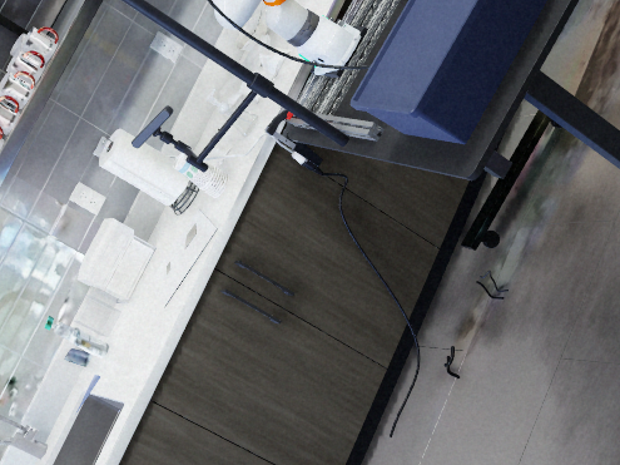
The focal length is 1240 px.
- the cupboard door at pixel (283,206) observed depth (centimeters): 400
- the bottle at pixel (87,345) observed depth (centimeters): 410
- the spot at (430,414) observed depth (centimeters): 401
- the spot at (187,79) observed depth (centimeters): 449
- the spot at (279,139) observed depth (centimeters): 388
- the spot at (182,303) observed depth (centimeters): 382
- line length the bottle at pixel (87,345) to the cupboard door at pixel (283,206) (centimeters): 80
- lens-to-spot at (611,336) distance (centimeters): 349
